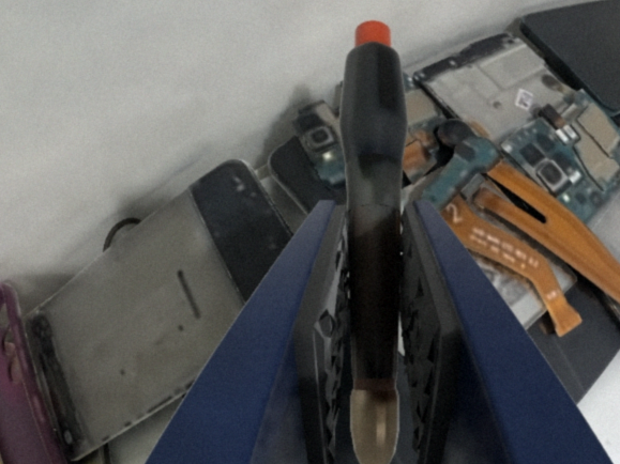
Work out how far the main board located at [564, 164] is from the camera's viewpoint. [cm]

roughly 14.3 centimeters

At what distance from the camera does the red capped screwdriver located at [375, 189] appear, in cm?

roughly 8.4 centimeters

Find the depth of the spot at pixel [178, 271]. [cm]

roughly 14.6 centimeters

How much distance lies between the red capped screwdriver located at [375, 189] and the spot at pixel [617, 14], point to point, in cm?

roughly 24.3 centimeters

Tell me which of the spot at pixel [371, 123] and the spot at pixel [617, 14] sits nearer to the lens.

the spot at pixel [371, 123]

